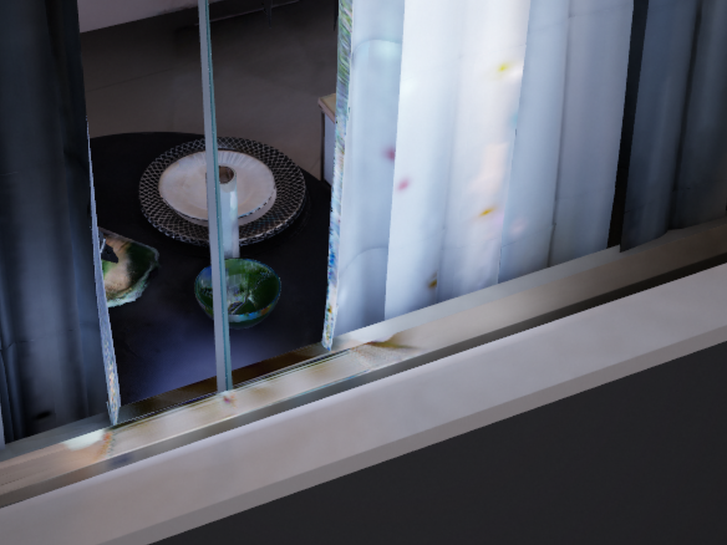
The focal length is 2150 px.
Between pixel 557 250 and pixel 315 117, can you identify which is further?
pixel 315 117

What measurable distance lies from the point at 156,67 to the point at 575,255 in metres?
2.070

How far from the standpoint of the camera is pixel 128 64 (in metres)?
5.179

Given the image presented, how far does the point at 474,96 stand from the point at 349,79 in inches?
10.29

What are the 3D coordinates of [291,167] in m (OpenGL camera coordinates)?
(-0.120, 0.177, -3.607)

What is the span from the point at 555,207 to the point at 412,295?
0.845 ft

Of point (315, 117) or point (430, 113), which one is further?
point (315, 117)

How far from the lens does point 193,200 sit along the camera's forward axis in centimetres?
354.6

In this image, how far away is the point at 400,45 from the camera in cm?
295.2

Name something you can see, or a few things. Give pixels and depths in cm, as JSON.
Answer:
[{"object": "pale curtain", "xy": [427, 35], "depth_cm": 286.9}, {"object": "dark grey curtain", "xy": [26, 281], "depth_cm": 292.7}]

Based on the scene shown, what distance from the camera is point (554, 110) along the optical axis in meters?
3.105

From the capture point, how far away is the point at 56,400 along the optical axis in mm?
3094

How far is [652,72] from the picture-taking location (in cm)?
310.6

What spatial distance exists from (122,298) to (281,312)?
0.830 feet

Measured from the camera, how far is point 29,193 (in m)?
2.828

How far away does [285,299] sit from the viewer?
11.159ft

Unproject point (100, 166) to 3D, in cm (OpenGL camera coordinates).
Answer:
(-44.7, 18.1, -364.8)

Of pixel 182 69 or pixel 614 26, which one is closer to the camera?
pixel 614 26
